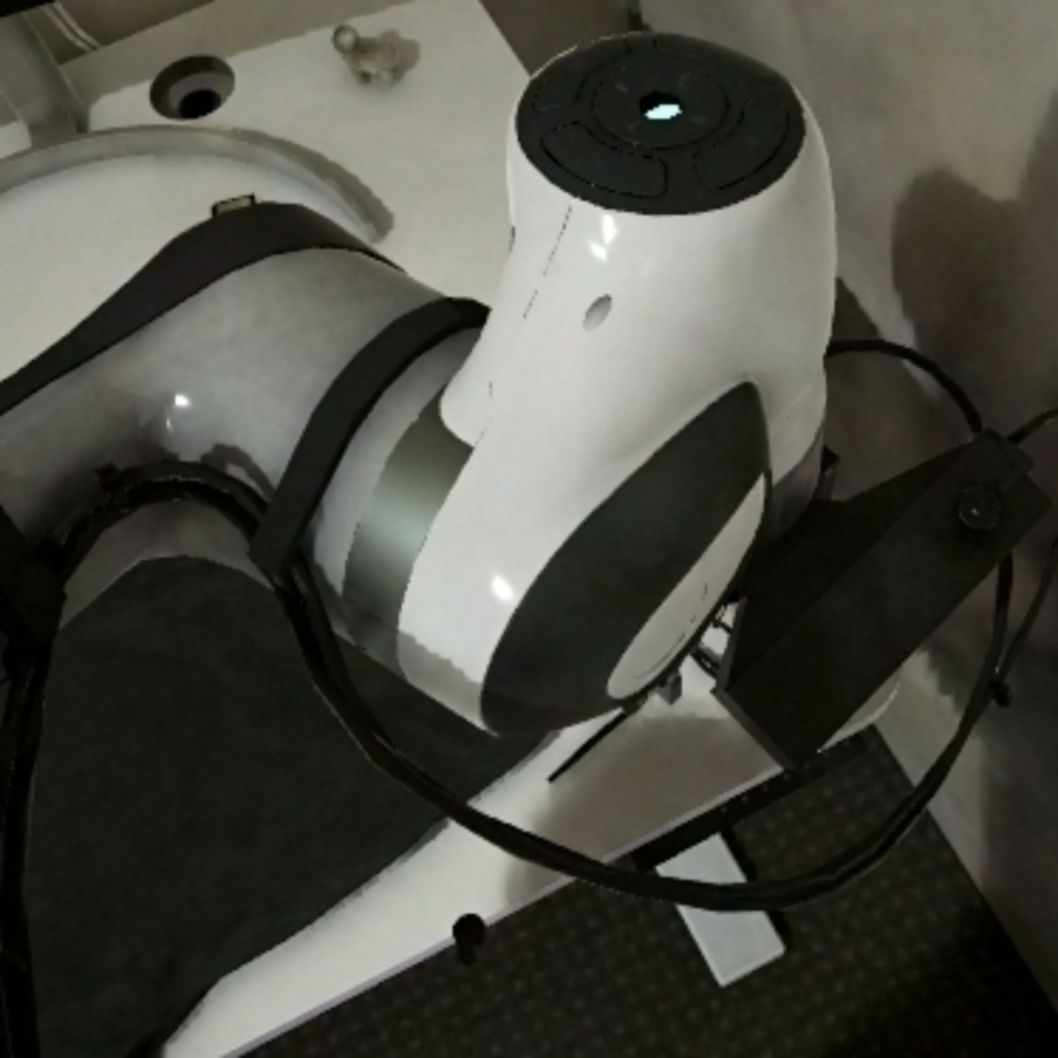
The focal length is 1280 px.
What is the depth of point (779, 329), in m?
0.327
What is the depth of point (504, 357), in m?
0.301
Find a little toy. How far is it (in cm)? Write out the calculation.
Position in the image: (346, 46)
Edges: (334, 48), (395, 70)
Apparent size = sqrt((395 - 334)**2 + (70 - 48)**2) = 65 px
Physical size ~ 4.5 cm
Depth = focal length * physical size / apparent size = 1280 * 4.5 / 65 = 88.6 cm
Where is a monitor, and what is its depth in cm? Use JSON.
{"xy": [4, 52], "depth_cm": 87.2}
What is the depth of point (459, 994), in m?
1.537
